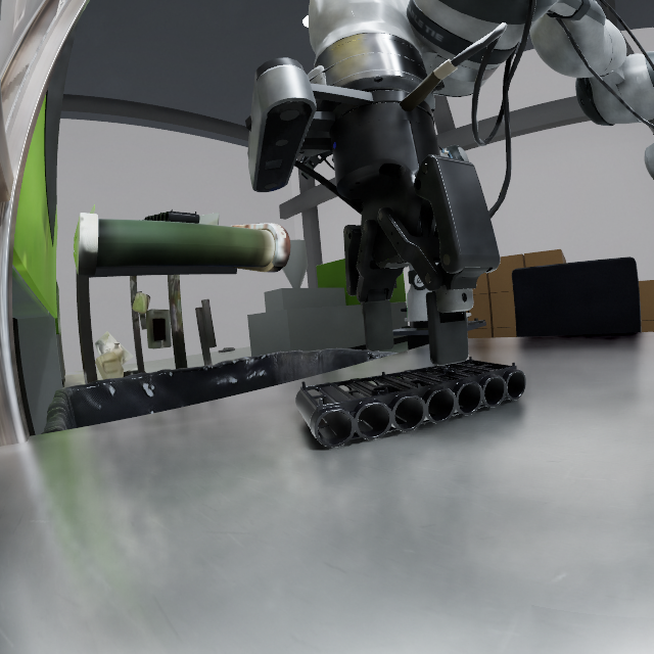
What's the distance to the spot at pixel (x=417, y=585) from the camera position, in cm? ~6.1 centimeters.
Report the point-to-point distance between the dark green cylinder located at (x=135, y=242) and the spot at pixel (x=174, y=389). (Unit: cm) ~37.5 centimeters.
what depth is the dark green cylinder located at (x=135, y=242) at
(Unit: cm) ~40.2 centimeters.
